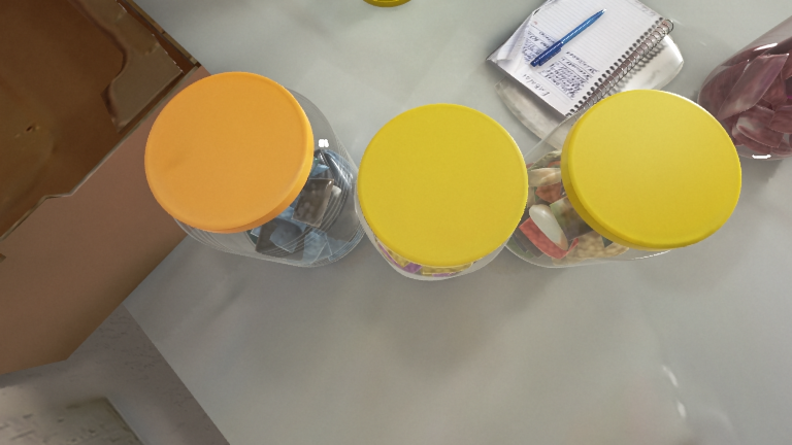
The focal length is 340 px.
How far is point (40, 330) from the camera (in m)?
0.352
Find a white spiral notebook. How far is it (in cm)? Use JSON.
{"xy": [585, 76], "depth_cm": 43.4}
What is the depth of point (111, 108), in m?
0.293
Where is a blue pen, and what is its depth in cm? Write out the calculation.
Position in the image: (590, 21)
Edges: (532, 65), (604, 12)
Size in pixels = sqrt((604 - 532)**2 + (65 - 12)**2) = 89 px
True size ~ 12.6 cm
Distance from the camera = focal length * true size / size in pixels = 340 * 12.6 / 89 = 48.1 cm
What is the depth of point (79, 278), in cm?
34.7
